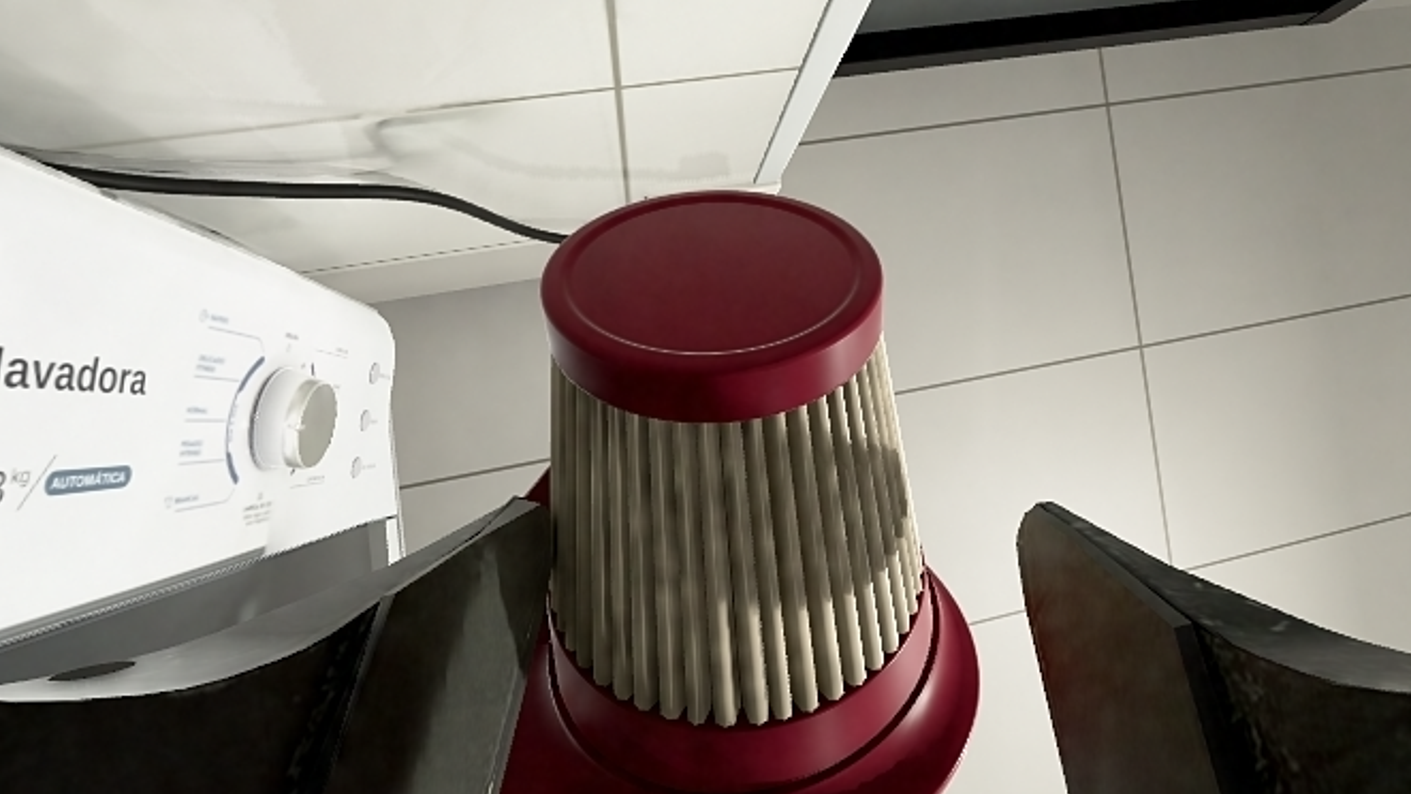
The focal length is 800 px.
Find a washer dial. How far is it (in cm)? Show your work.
Location: (284, 421)
Opposite edges: (291, 467), (297, 371)
Size in the image = √((297 - 291)² + (467 - 371)²) = 96 px
Actual size ≈ 5.5 cm
Depth = focal length × actual size / size in the image = 800 × 5.5 / 96 = 45.8 cm
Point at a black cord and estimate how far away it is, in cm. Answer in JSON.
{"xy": [442, 199], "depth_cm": 51.5}
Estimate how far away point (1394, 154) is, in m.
1.12
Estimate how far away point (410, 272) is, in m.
0.78
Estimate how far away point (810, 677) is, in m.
0.14
